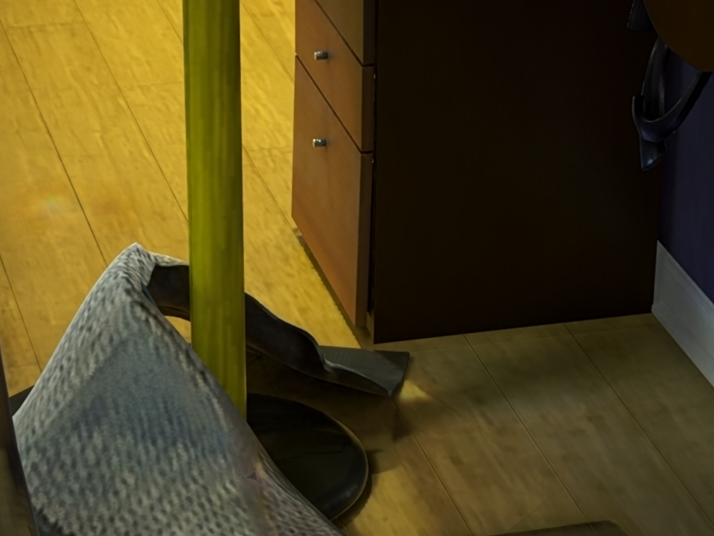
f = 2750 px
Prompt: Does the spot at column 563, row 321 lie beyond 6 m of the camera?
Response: no

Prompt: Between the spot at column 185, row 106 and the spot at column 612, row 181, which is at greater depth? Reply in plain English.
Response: It would be the spot at column 612, row 181.

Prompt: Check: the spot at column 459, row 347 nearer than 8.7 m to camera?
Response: yes

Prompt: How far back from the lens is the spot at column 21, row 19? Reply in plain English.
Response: Depth: 4.63 m.

